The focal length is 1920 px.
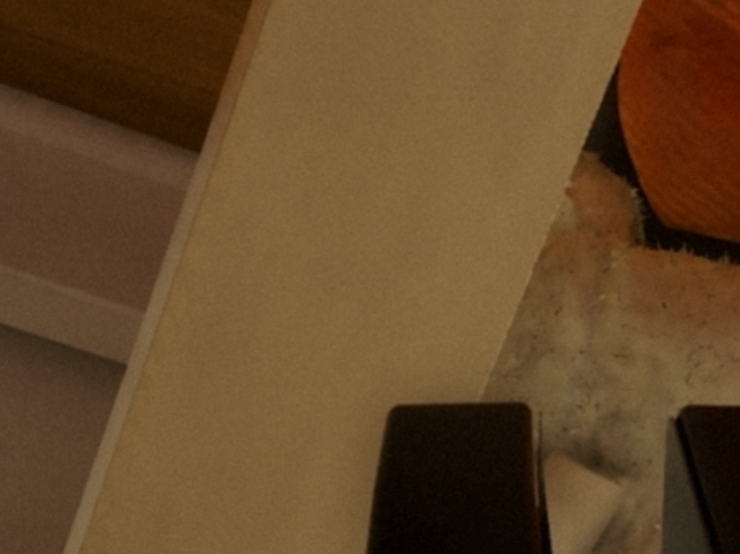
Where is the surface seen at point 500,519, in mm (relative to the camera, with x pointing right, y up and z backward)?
(5, -10, -80)

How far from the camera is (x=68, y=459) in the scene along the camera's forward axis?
642 mm

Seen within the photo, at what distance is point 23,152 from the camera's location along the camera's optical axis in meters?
0.83

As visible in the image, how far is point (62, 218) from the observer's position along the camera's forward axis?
0.77 m

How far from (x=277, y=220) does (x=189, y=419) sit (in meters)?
0.01

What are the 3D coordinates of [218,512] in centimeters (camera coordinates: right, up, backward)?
(-1.0, -1.6, -13.3)

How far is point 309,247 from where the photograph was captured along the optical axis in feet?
0.41

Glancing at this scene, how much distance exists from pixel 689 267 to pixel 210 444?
0.16 meters

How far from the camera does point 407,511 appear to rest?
8.1 centimetres

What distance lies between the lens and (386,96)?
0.403ft

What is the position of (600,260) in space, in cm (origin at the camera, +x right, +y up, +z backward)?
(3.4, 0.2, -28.3)

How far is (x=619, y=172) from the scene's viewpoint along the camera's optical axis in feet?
1.02

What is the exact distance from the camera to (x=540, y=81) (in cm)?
12.5

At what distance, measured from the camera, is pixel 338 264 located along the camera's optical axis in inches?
5.01
